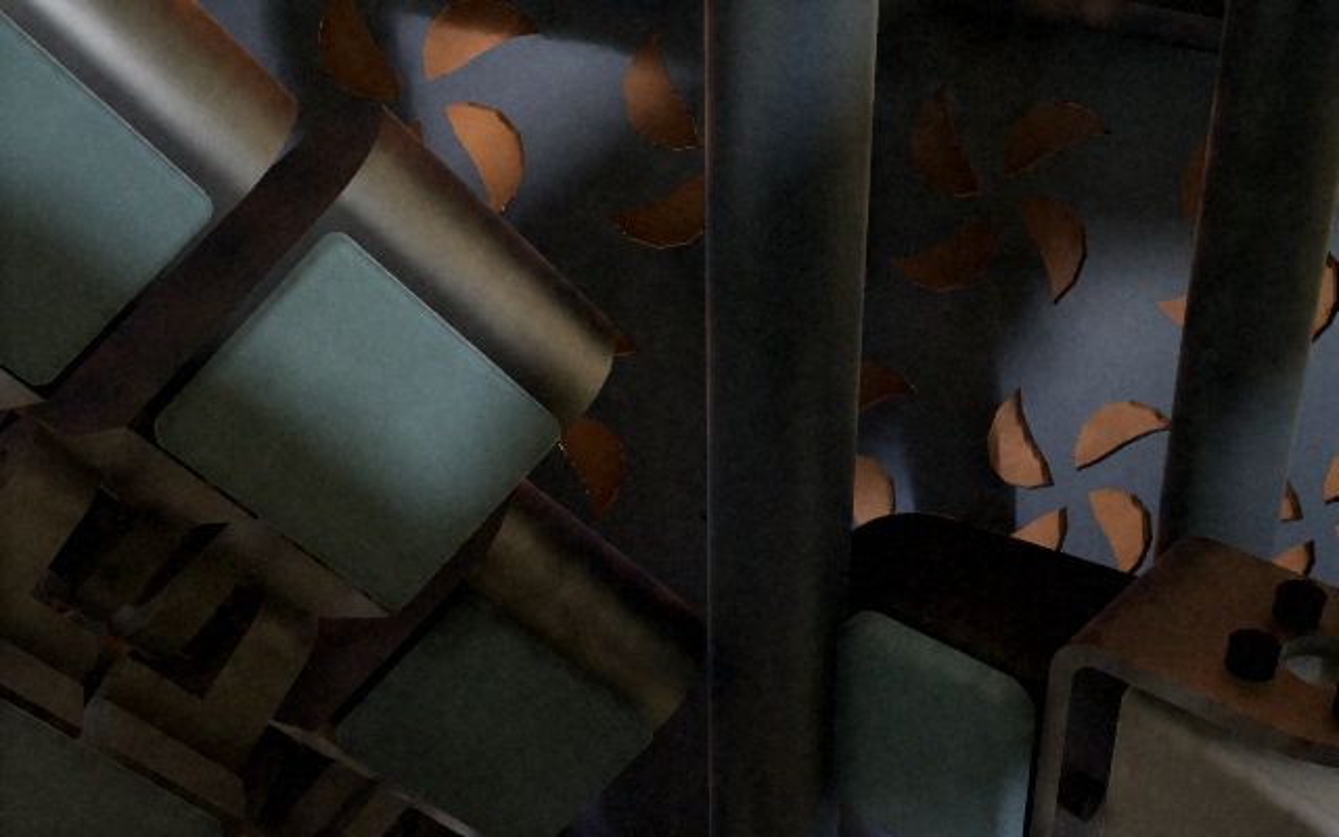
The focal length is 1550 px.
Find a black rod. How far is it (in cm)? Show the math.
Location: (779, 649)
Edge pixels: (707, 418), (857, 418)
Apparent size = 857 - 707 = 150 px
Real size ~ 1.2 cm
Depth = focal length * real size / apparent size = 1550 * 1.2 / 150 = 12.4 cm
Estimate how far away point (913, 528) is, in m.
0.14
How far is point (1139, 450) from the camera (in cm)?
20.5
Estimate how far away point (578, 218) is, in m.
0.19
